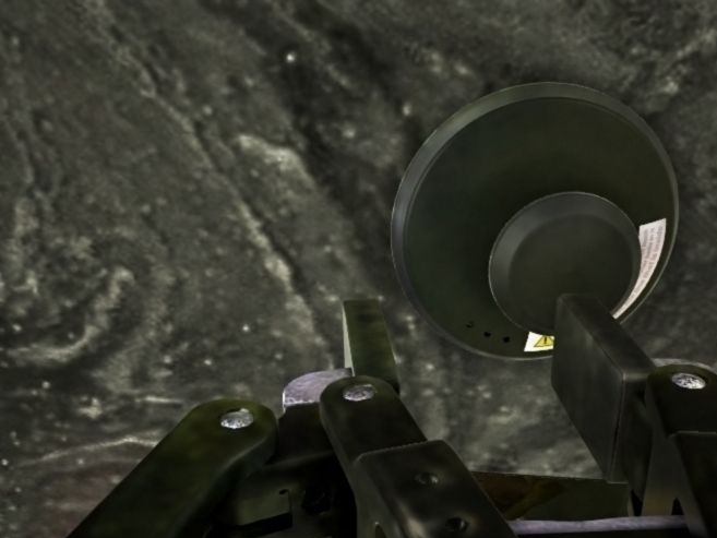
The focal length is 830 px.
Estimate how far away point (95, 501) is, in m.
0.280
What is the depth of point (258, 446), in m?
0.114
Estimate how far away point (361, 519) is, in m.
0.106
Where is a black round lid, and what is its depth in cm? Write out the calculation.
Position in the image: (511, 211)
Edges: (400, 282), (667, 154)
Size in the image = √((667 − 400)² + (282 − 154)²) = 296 px
True size ≈ 7.9 cm
Distance = focal length × true size ÷ size in the image = 830 × 7.9 ÷ 296 = 22.2 cm
